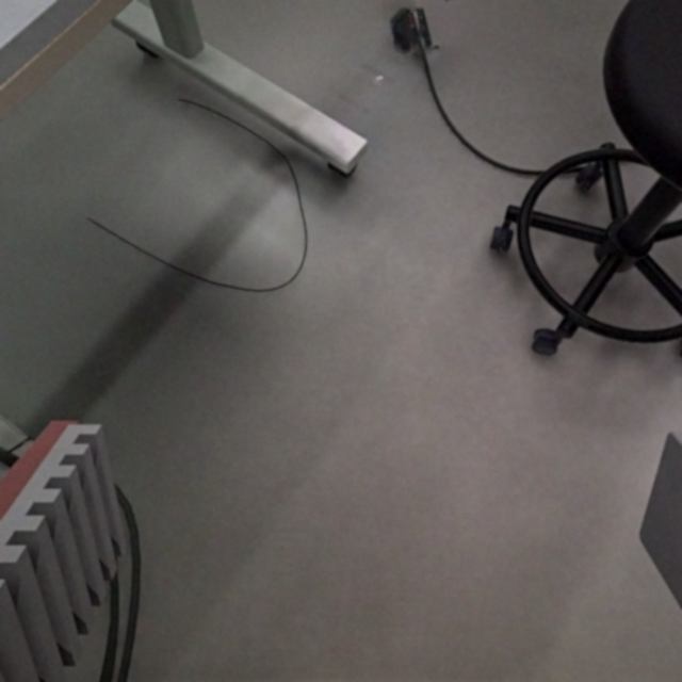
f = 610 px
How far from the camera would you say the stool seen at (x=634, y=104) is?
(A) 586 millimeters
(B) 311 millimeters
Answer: (A)
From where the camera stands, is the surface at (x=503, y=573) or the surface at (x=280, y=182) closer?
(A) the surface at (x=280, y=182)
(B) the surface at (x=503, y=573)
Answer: (B)
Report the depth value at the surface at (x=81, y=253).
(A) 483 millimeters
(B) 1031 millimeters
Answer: (B)
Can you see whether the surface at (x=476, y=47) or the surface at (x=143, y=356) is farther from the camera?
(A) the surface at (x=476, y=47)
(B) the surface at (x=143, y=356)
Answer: (A)
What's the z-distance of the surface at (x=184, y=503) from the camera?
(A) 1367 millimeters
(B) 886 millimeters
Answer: (B)
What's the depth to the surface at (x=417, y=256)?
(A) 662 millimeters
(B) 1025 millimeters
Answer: (B)
